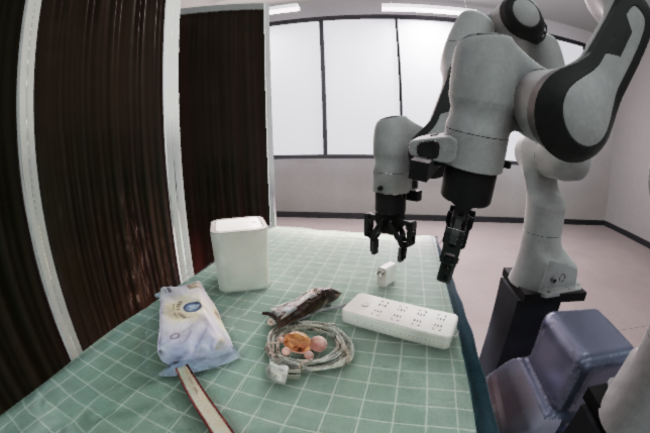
Query: For this image, determine the depth of the white power strip at (444, 327). Give it in cm.
Result: It's roughly 51.4 cm from the lens.
Query: Is the white bin more than 20 cm in width? Answer yes or no.
Result: No.
Query: For my depth test, please say which of the wet wipes pack and the white bin is the farther object.
Result: The farther one is the white bin.
